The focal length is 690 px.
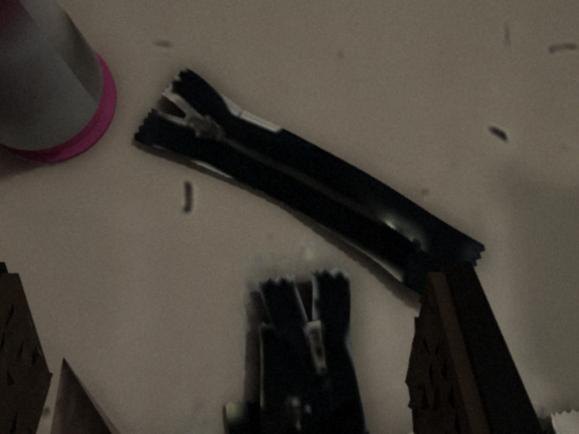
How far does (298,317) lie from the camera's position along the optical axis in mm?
294

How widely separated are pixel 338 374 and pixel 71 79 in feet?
0.533

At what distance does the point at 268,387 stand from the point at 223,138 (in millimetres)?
113

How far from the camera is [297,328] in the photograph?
0.960ft

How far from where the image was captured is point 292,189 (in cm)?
31.3

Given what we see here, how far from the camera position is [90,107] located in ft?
0.987

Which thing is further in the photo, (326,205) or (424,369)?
(326,205)

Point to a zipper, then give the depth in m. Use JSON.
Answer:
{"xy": [393, 224], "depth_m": 0.306}

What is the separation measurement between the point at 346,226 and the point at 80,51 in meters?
0.134

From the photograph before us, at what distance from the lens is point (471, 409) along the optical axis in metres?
0.080

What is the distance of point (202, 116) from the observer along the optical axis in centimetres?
31.5

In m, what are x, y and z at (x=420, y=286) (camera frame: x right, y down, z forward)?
(0.056, 0.030, 0.300)

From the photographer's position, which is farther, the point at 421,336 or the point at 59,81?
the point at 59,81

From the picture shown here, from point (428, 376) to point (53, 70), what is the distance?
21.3cm

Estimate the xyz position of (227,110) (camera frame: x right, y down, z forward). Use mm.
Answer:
(-28, -49, 319)

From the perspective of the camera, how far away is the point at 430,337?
0.095 metres

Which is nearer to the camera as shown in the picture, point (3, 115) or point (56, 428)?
point (3, 115)

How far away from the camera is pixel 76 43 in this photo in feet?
0.904
